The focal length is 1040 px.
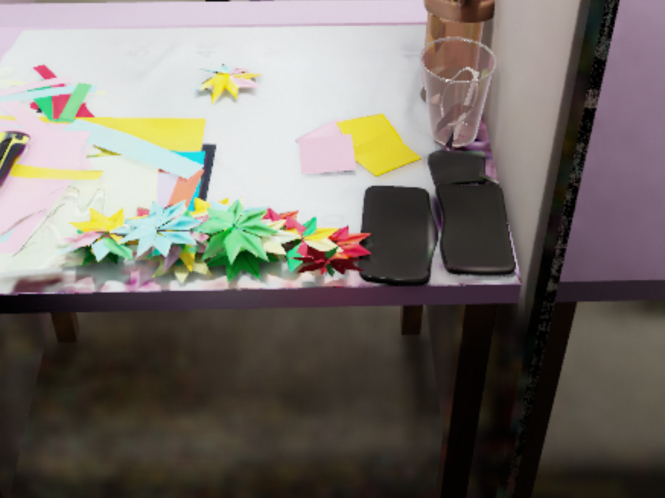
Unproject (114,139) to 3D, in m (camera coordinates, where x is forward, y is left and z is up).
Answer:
(1.403, 0.291, 0.146)

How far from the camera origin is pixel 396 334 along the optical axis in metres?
2.168

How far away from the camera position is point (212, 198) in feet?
4.368

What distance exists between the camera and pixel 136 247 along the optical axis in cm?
125.2

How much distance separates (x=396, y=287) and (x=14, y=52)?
746 mm

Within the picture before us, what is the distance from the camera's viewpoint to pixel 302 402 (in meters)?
2.031

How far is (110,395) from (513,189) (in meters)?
1.081

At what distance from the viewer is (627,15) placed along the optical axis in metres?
1.672

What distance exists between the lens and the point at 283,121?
145.7 centimetres

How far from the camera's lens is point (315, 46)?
5.252 ft

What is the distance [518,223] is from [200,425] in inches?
37.86

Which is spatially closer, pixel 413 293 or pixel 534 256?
pixel 534 256

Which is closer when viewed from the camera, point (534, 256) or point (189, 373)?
point (534, 256)

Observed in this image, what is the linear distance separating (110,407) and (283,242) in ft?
3.059

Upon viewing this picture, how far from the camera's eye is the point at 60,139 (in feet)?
4.613

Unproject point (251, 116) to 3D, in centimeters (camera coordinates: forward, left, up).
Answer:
(146.5, 11.3, 18.5)

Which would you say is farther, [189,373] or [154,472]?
[189,373]
